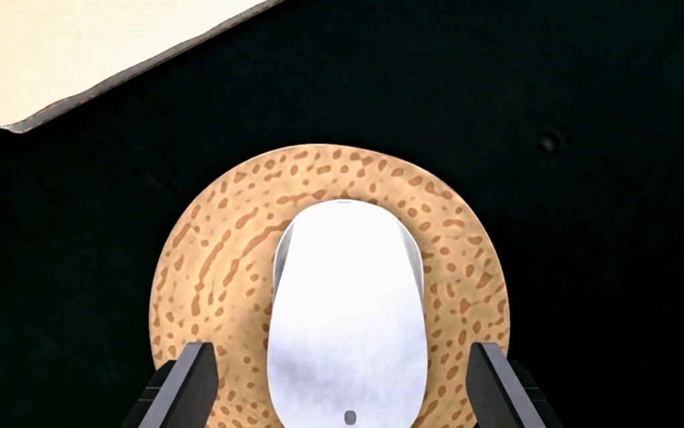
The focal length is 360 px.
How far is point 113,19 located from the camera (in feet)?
0.483

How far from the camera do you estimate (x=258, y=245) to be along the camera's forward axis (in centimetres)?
15.2

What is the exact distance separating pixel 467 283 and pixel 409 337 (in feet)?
0.140

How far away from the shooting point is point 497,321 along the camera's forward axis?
0.154m

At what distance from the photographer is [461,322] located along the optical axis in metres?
0.154

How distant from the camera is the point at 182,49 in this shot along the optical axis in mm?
156

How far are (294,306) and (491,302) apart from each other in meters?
0.085

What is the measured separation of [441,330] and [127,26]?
181 mm

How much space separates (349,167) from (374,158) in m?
0.011

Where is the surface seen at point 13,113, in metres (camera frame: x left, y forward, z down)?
(0.132, 0.146, -0.040)

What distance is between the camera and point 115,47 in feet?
0.484

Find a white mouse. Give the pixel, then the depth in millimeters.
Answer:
[347,295], 119 millimeters

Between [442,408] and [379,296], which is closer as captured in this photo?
[379,296]

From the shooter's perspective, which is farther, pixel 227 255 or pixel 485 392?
pixel 227 255

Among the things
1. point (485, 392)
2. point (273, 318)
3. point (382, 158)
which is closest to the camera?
point (485, 392)

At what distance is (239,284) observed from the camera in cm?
15.3

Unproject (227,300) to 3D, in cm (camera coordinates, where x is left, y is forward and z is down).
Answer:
(4.9, 15.4, 3.7)

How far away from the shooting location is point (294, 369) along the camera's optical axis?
0.414ft
